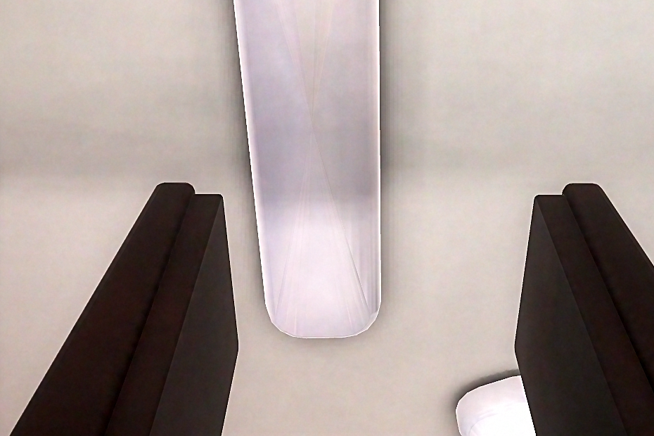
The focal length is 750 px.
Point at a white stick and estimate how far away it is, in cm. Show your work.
Position in the image: (306, 204)
Edges: (246, 117), (379, 115)
Size in pixels = √((379 - 246)² + (117 - 115)²) = 133 px
True size ≈ 2.0 cm
Distance = focal length · true size / size in pixels = 750 · 2.0 / 133 = 11.3 cm
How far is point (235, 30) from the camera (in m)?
0.112
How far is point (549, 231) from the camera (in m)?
0.073
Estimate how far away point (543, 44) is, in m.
0.114
